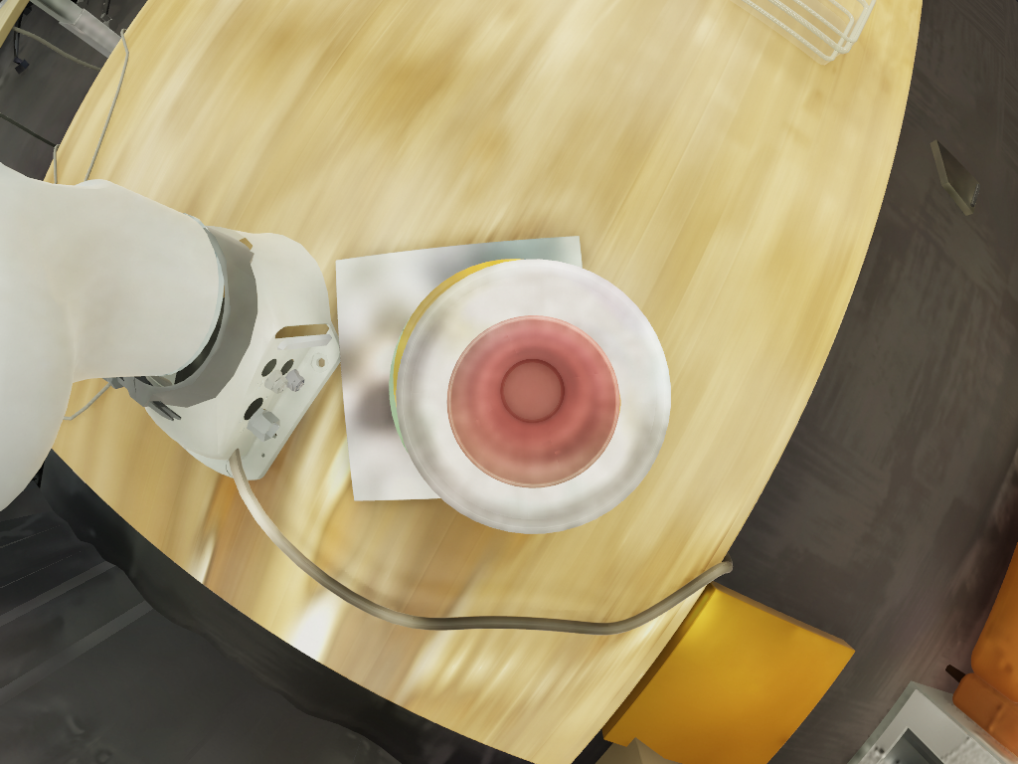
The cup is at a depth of 378mm.
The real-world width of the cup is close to 88mm.
